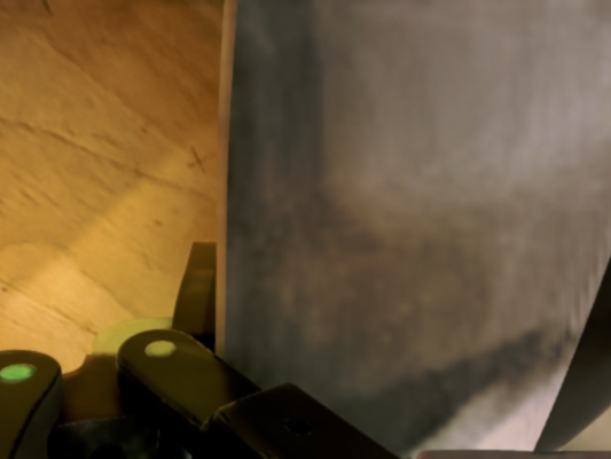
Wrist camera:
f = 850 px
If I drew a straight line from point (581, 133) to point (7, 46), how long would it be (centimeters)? 16.8
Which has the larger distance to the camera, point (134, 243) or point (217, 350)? point (134, 243)
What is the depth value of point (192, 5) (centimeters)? 23.8
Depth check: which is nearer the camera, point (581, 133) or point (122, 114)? point (581, 133)
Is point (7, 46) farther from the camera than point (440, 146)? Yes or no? yes
